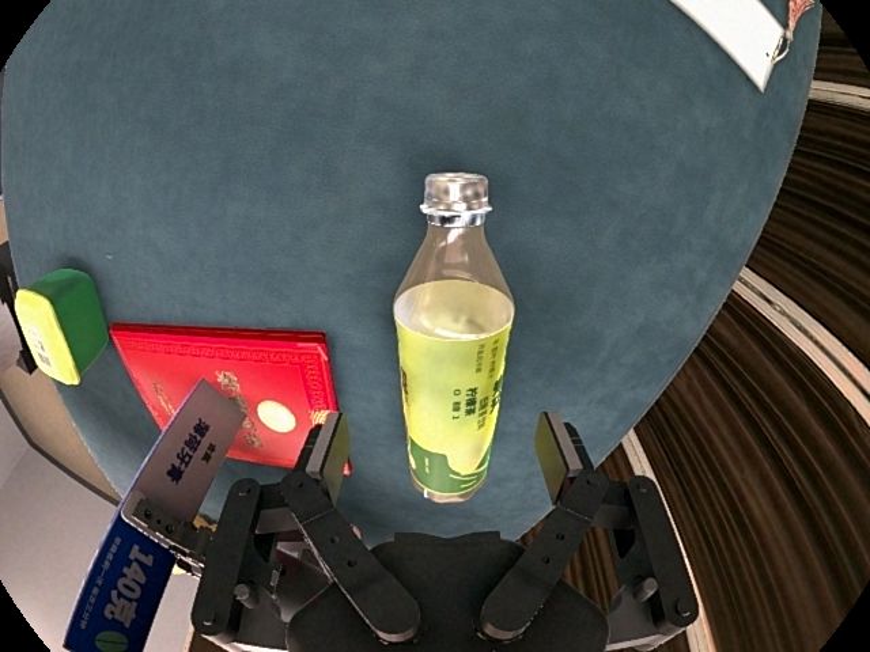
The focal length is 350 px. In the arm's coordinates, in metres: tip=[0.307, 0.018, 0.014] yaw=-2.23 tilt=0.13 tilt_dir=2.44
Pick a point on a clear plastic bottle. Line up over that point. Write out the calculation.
Clear plastic bottle: pixel (454, 424)
Where the gripper would land: (442, 392)
Offset right in the picture ≈ 0.007 m
Offset up in the picture ≈ -0.024 m
Picture right, in the arm's axes = (cos(yaw), sin(yaw)) = (cos(-2.23), sin(-2.23)) = (-0.612, -0.790)
Picture up, in the arm's axes = (-sin(yaw), cos(yaw)) = (0.790, -0.612)
Move = offset right * picture right + offset up * picture up = 0.007 * (-0.612, -0.790) + (-0.024) * (0.790, -0.612) = (-0.023, 0.009) m
New position = tip + move = (0.307, 0.018) + (-0.023, 0.009) = (0.284, 0.027) m
Length of the move = sqrt((-0.023)^2 + 0.009^2) = 0.025 m
Already lined up (within 0.02 m)? 0.025 >= 0.02, so no
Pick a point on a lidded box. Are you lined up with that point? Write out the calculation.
Lidded box: pixel (53, 332)
Where the gripper would land: (442, 392)
Offset right in the picture ≈ -0.300 m
Offset up in the picture ≈ 0.034 m
Picture right, in the arm's axes = (cos(yaw), sin(yaw)) = (cos(-2.23), sin(-2.23)) = (-0.612, -0.790)
Picture up, in the arm's axes = (-sin(yaw), cos(yaw)) = (0.790, -0.612)
Move = offset right * picture right + offset up * picture up = -0.300 * (-0.612, -0.790) + 0.034 * (0.790, -0.612) = (0.210, 0.216) m
New position = tip + move = (0.307, 0.018) + (0.210, 0.216) = (0.517, 0.234) m
Length of the move = sqrt(0.210^2 + 0.216^2) = 0.301 m
Lined up (within 0.02 m)? 0.301 >= 0.02, so no
